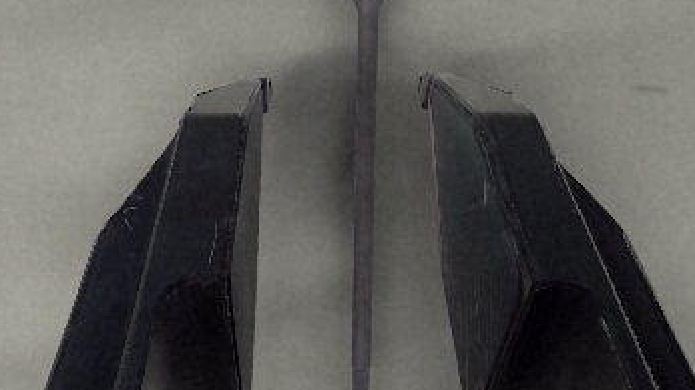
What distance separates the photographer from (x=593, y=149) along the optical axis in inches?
4.71

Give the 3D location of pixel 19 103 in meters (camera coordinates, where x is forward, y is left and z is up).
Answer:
(0.112, 0.055, 0.015)

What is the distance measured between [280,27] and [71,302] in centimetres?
5.9

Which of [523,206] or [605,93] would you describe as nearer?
[523,206]

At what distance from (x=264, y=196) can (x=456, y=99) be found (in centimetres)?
4.3

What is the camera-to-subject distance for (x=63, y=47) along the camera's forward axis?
11.2cm

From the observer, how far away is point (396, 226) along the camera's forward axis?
11.8 centimetres

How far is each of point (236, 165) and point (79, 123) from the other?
0.056m

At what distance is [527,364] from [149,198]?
0.043 meters

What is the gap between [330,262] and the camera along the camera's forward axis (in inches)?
4.63

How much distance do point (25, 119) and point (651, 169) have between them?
4.27 inches

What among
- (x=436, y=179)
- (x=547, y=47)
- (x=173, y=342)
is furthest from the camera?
(x=547, y=47)

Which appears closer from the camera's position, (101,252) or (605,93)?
(101,252)

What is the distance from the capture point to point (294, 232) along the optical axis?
0.117 meters

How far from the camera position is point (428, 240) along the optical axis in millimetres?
119

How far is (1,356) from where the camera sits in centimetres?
11.4

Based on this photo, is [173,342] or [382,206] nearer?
[173,342]

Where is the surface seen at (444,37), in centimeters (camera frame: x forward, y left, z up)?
(11.7, -1.7, 2.7)

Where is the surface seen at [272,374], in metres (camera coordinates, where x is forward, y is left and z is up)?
(0.118, 0.013, -0.031)

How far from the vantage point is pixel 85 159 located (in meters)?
0.113

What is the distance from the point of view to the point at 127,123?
11.3cm

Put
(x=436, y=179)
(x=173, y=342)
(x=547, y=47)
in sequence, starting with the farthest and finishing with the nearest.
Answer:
(x=547, y=47)
(x=436, y=179)
(x=173, y=342)

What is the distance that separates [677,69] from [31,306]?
0.391 ft
